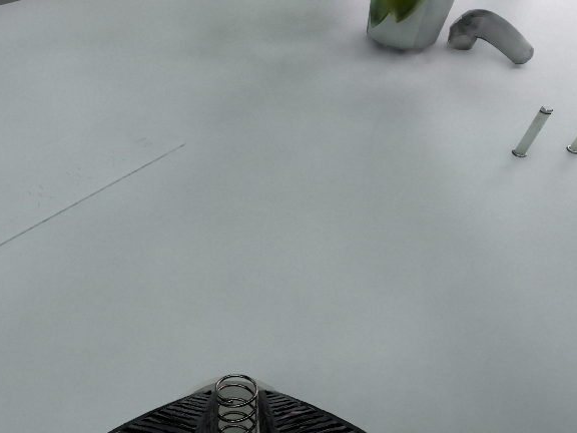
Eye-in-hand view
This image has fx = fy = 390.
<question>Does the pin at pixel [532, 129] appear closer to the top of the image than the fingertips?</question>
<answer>yes</answer>
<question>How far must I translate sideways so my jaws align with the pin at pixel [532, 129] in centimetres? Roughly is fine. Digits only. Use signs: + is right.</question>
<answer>31</answer>
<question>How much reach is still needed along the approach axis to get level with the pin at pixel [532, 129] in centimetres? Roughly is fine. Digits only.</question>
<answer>27</answer>
